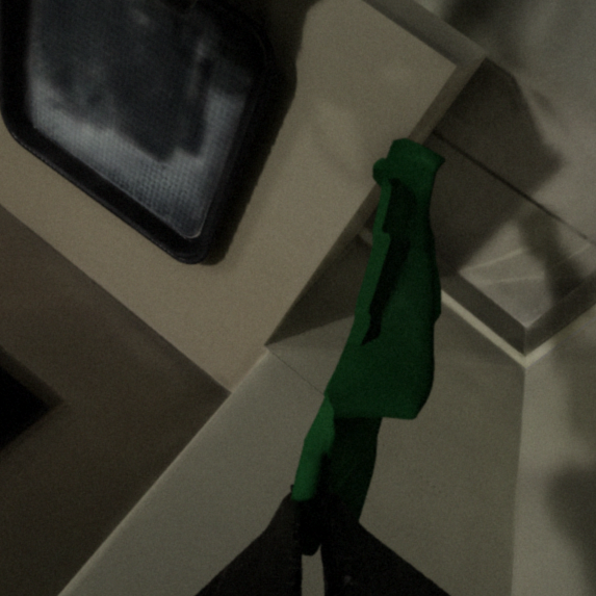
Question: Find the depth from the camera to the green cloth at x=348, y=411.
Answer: about 5.4 inches

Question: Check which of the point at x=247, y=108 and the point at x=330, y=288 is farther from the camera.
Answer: the point at x=330, y=288

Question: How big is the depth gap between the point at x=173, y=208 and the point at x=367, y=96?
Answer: about 4.5 inches

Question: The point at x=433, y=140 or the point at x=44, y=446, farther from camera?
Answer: the point at x=433, y=140

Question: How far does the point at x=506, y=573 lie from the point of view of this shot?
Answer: about 16.5 inches

